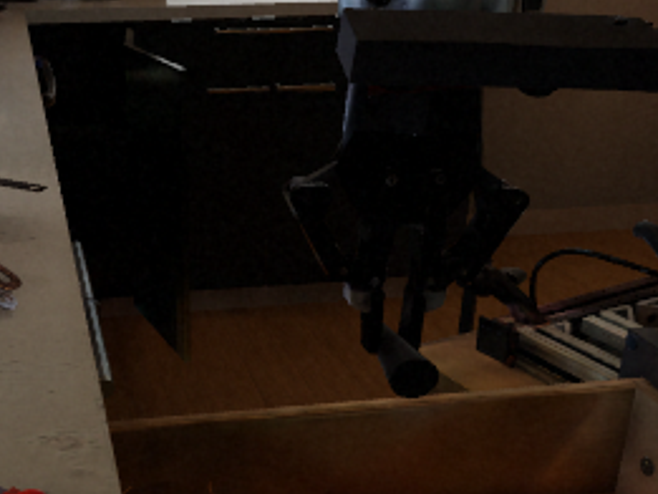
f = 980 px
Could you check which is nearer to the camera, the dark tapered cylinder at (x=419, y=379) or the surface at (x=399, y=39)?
The surface at (x=399, y=39)
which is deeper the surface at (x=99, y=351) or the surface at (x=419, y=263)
The surface at (x=99, y=351)
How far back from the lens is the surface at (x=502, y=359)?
981 mm
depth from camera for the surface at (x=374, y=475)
679 mm
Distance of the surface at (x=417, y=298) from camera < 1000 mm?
Yes
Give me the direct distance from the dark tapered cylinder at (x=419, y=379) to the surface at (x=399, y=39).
199 mm
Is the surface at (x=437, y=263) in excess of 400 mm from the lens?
Yes
